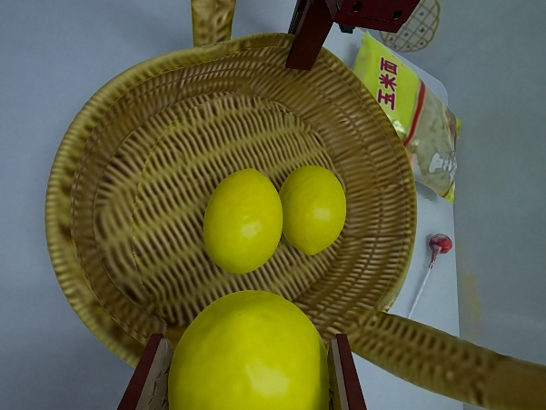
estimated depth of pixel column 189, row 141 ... 252 mm
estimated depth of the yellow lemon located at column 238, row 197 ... 204 mm
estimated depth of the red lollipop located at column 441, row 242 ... 358 mm
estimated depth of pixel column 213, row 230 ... 203 mm
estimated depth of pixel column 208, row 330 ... 92 mm
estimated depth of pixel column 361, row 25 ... 165 mm
